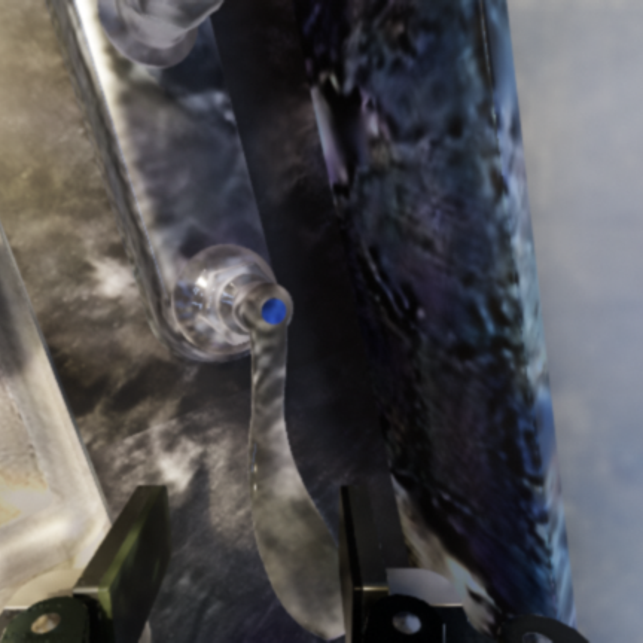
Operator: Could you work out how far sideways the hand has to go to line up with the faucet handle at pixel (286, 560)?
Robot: 7 mm to the right
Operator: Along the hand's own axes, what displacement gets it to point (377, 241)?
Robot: 44 mm to the right; 64 mm up; 106 mm forward
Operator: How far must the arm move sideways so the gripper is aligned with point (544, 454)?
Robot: 98 mm to the right
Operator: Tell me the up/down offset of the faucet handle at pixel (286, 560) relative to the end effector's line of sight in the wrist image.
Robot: 28 mm down
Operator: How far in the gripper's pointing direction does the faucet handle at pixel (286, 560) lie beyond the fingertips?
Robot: 20 mm
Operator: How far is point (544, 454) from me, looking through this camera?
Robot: 178 mm
